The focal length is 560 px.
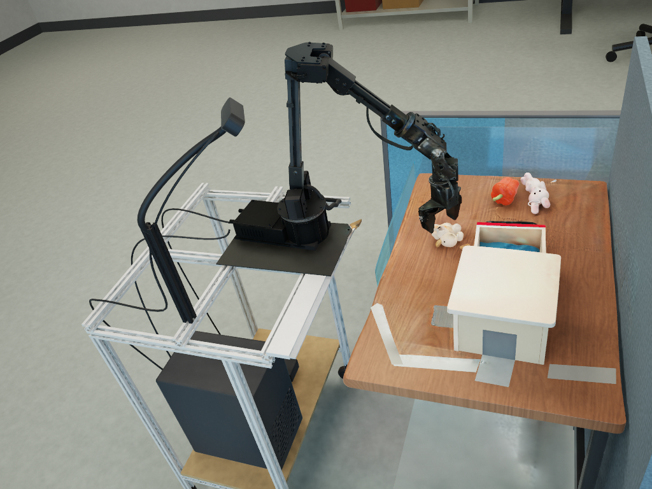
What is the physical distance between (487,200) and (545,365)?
0.440 meters

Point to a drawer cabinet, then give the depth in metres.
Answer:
[533, 283], 0.841 metres

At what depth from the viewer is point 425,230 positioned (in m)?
1.145

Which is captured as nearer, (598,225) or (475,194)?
(598,225)

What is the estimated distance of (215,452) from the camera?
4.651ft

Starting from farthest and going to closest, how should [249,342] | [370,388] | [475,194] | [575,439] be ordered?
[249,342], [475,194], [575,439], [370,388]

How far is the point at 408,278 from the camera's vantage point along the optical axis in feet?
3.419

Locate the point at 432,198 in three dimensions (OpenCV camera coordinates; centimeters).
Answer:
(20.2, -8.8, 106.9)

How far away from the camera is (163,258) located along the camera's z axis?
0.946 metres

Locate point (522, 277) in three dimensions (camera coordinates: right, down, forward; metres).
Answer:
(0.299, 0.050, 0.854)

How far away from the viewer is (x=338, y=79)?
935 mm

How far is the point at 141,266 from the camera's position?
3.989 ft

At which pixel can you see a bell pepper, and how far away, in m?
[506,193], 1.144 m

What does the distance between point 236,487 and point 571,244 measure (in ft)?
3.131

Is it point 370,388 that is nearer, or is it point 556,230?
point 370,388

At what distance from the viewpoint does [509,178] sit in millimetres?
1173

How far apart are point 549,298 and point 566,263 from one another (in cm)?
22.7

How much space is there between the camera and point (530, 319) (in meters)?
0.789

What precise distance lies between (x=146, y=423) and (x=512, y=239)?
0.914 m

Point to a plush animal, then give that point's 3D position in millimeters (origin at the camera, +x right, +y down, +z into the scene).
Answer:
[534, 184], at (434, -125, 1166)
